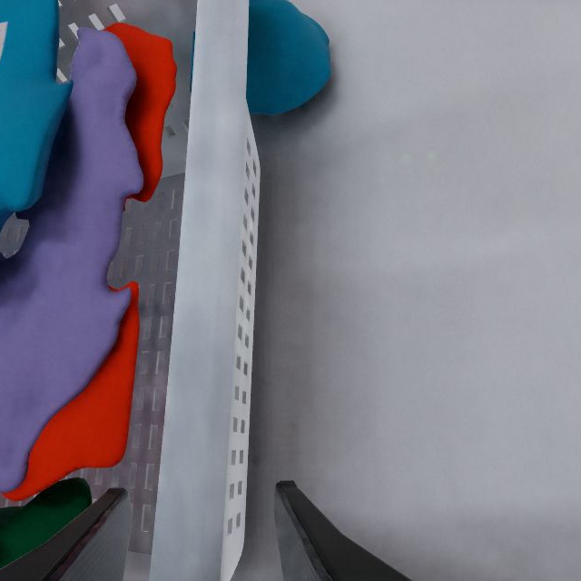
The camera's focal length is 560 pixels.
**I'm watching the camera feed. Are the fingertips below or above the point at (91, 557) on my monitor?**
above

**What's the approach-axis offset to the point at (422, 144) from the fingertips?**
about 11.9 centimetres

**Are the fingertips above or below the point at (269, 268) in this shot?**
below

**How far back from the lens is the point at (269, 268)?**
about 23.1 centimetres

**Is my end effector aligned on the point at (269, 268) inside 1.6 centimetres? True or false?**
false

